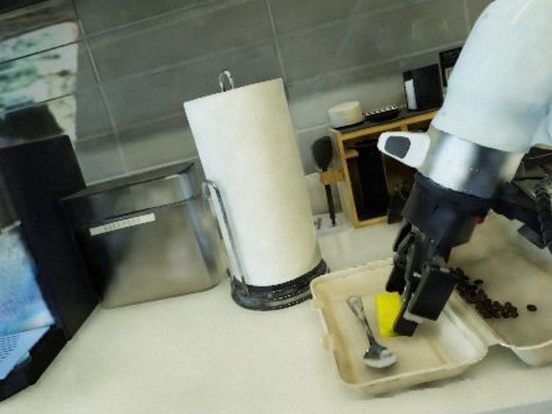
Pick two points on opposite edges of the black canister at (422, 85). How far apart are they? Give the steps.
True size ~ 8.1 cm
Opposite edges: (420, 68), (426, 110)
Size in the image = sqrt((426 - 420)**2 + (110 - 68)**2) = 42 px
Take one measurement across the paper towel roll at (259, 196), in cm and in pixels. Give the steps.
True size ~ 27.9 cm
Opposite edges: (232, 89), (282, 282)
Size in the image = sqrt((282 - 232)**2 + (282 - 89)**2) = 199 px
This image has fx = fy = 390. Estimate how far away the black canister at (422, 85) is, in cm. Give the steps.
Depth = focal length * true size / size in the image = 390 * 8.1 / 42 = 75.2 cm
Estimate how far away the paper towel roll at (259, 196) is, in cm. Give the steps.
Depth = focal length * true size / size in the image = 390 * 27.9 / 199 = 54.7 cm
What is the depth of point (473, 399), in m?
0.35
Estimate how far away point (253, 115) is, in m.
0.51
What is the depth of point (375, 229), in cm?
76.0
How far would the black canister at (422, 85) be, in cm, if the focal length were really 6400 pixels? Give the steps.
Depth = focal length * true size / size in the image = 6400 * 8.1 / 42 = 1234.3 cm
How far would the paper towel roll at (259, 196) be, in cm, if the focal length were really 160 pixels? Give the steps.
Depth = focal length * true size / size in the image = 160 * 27.9 / 199 = 22.4 cm
